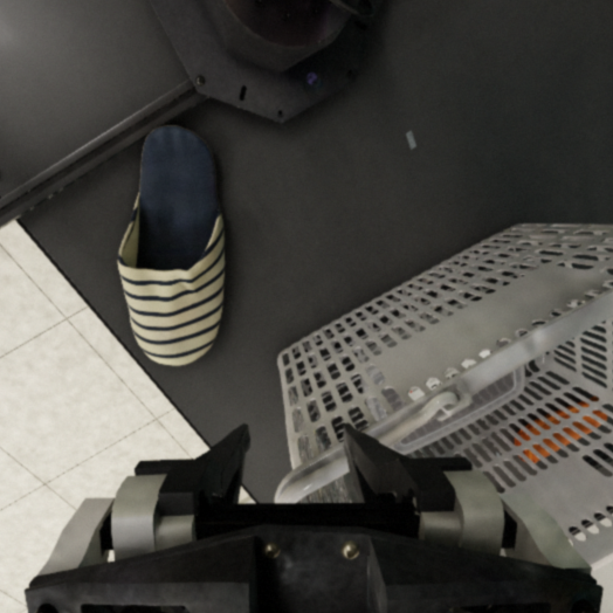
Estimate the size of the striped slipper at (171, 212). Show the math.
True span: about 25.0 cm
Edge pixels: (171, 125), (171, 364)
Span in pixels = 364 - 125 = 239 px
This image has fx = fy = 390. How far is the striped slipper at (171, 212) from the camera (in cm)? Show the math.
Depth = focal length * true span / span in pixels = 390 * 25.0 / 239 = 40.8 cm
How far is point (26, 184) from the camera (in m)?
0.365
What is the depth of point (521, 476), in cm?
73.2
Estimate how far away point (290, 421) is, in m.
0.357
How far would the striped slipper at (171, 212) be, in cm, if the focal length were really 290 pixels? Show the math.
Depth = focal length * true span / span in pixels = 290 * 25.0 / 239 = 30.3 cm
